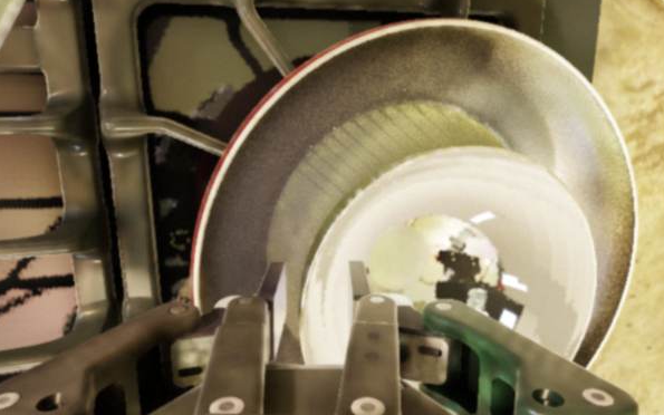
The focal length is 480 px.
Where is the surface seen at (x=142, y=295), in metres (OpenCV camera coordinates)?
(-0.094, 0.044, 0.241)

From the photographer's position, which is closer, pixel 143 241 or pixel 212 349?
pixel 212 349

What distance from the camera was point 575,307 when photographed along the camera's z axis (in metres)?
0.20

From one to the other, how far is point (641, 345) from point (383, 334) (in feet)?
1.17

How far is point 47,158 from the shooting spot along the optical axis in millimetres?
243

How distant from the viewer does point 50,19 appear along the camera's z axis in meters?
0.21

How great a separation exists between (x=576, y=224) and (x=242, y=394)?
0.15 m

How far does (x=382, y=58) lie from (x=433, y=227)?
0.08 metres

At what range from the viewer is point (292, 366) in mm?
114

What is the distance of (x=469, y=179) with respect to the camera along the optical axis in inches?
8.30

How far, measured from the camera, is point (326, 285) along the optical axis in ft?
0.70

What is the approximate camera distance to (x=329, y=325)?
21.3cm

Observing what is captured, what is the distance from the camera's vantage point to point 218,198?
190mm

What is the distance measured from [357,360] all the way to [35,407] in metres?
0.06

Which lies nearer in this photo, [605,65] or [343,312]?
[343,312]

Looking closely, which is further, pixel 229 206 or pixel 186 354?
pixel 229 206

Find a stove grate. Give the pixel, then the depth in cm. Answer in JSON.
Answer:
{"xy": [68, 63], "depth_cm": 21.1}

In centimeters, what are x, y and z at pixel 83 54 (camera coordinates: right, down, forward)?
(-11.0, -6.8, 21.6)
